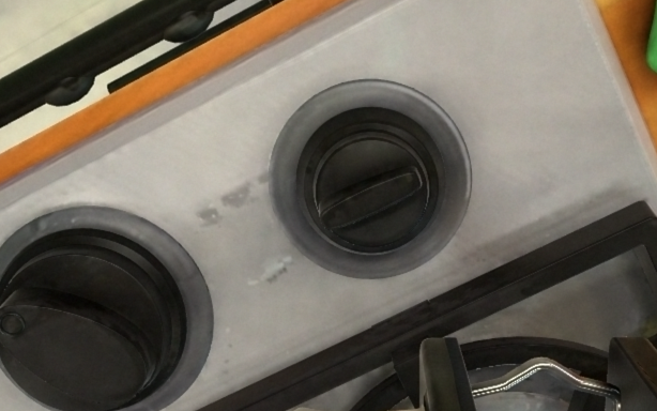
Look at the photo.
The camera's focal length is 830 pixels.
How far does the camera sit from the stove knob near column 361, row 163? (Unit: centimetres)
About 18.9 centimetres from the camera.
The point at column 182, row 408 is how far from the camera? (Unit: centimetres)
22.5 centimetres or so.
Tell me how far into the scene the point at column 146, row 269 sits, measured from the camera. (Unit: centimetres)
Looks like 20.7 centimetres.
